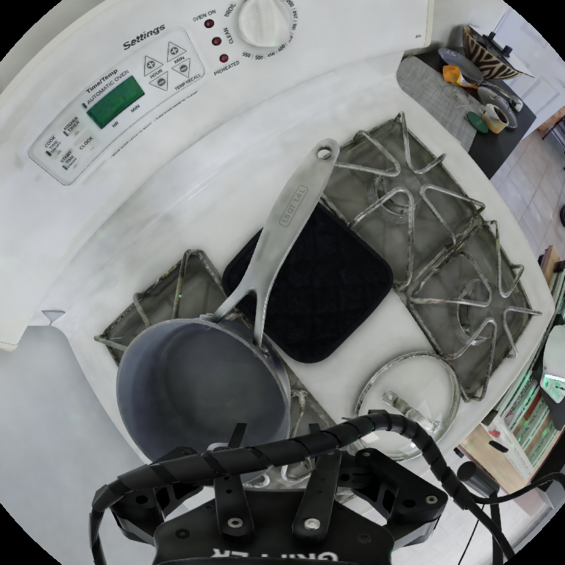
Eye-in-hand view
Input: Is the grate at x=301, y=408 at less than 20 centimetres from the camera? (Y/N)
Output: N
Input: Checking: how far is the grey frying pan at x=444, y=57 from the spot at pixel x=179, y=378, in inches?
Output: About 51.3 inches.
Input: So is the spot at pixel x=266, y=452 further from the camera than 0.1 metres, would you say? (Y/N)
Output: N
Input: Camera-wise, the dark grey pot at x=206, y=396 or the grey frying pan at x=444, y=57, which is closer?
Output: That would be the dark grey pot.
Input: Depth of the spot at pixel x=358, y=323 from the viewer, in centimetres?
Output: It's roughly 28.9 centimetres from the lens.
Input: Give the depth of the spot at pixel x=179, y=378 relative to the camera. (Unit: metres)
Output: 0.265 metres or so.
